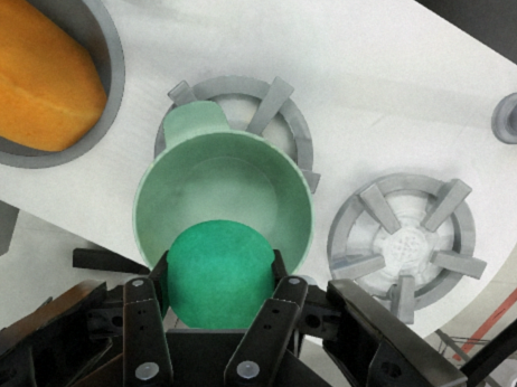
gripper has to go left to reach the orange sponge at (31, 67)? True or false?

True.

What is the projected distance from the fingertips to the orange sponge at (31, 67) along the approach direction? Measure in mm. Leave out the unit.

73

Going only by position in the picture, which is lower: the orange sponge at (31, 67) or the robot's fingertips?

The robot's fingertips.

